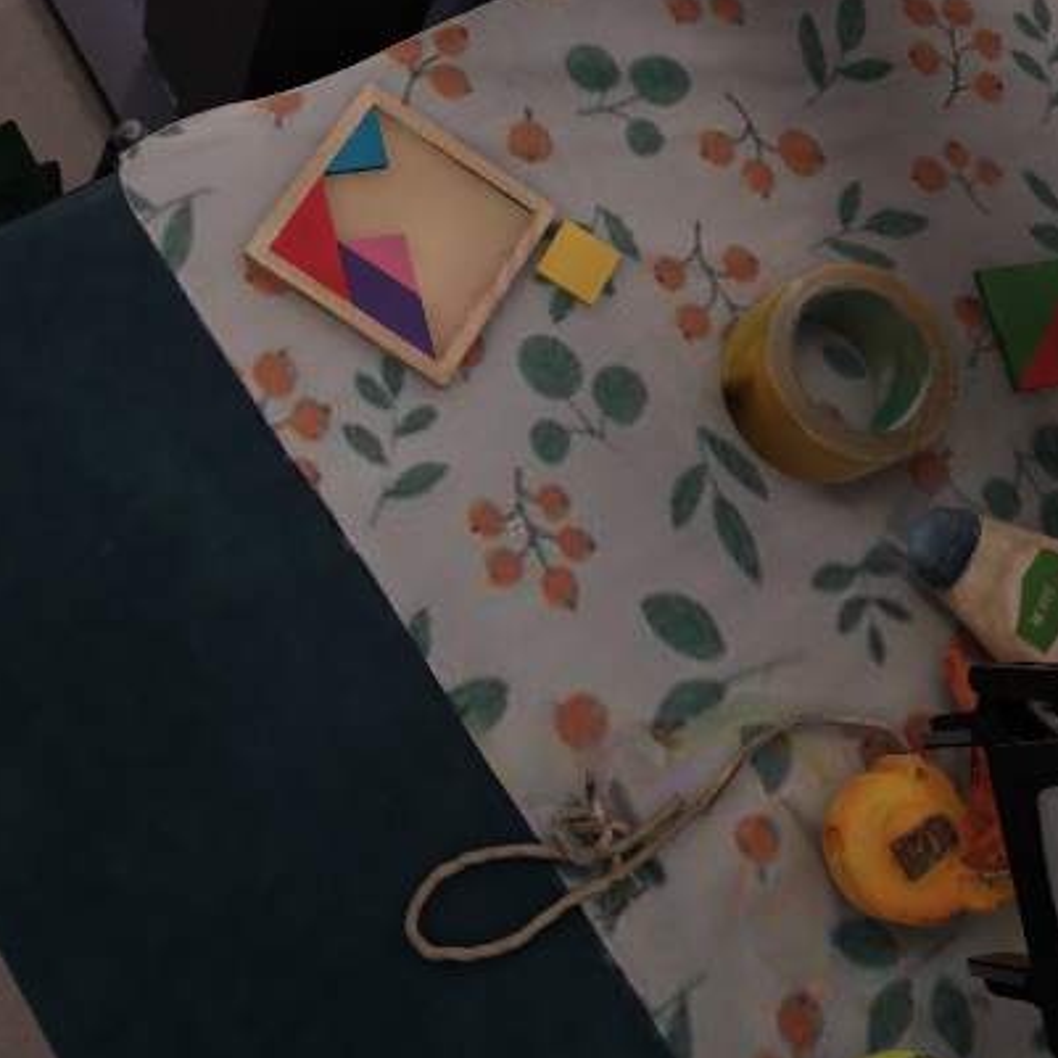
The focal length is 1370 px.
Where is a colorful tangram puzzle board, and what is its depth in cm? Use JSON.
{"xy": [489, 222], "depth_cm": 71.5}
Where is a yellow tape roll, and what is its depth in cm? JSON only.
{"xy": [911, 339], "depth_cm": 70.0}
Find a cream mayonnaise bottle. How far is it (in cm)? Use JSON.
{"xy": [1019, 587], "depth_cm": 67.4}
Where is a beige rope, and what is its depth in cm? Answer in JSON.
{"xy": [565, 903], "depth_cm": 61.8}
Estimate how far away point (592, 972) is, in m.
0.617
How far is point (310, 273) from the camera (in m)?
0.680
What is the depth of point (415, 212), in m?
0.708
